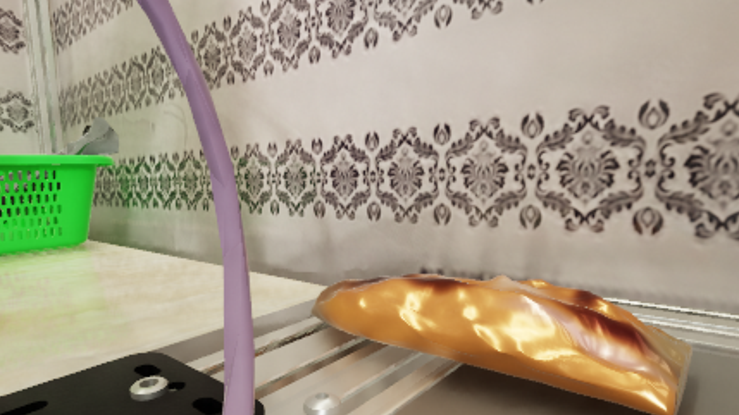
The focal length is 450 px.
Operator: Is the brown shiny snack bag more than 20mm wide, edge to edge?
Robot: Yes
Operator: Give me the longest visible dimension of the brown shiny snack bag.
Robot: Roughly 127mm
